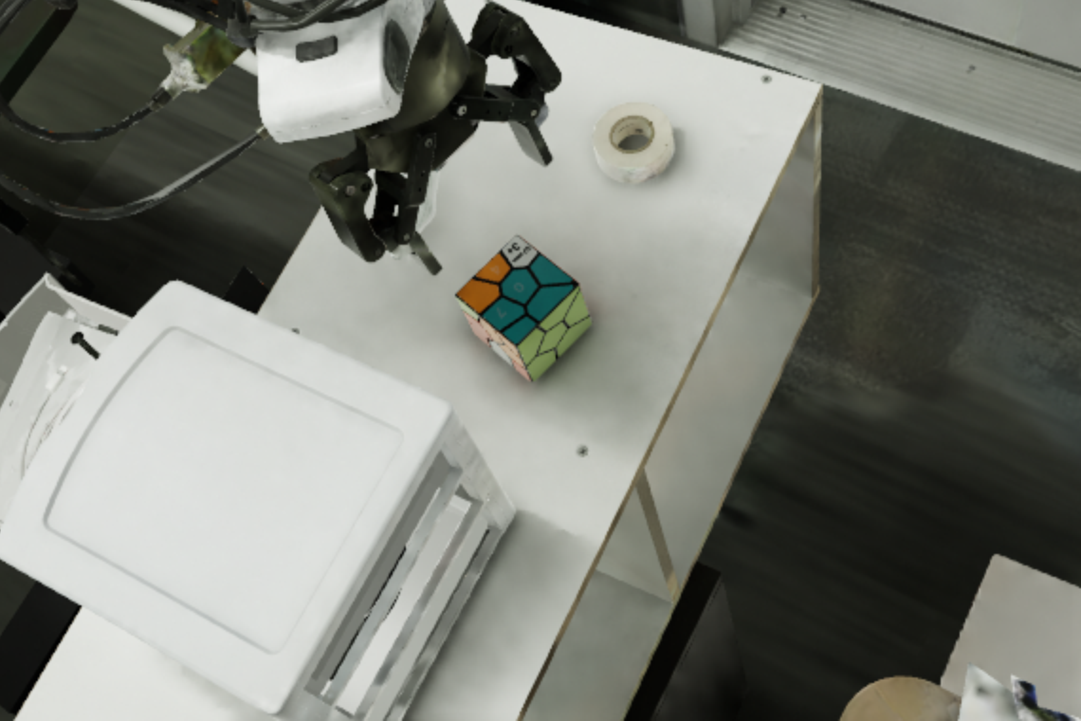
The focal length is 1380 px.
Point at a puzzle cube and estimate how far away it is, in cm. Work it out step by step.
Pixel: (509, 315)
Edge pixels: (484, 265), (566, 347)
Apparent span = sqrt((566 - 484)^2 + (347 - 265)^2) = 116 px
Real span: about 7.7 cm
Distance = focal length * real span / apparent span = 1380 * 7.7 / 116 = 91.6 cm
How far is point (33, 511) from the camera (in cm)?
74.0
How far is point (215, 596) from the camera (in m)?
0.699
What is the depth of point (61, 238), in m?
2.063
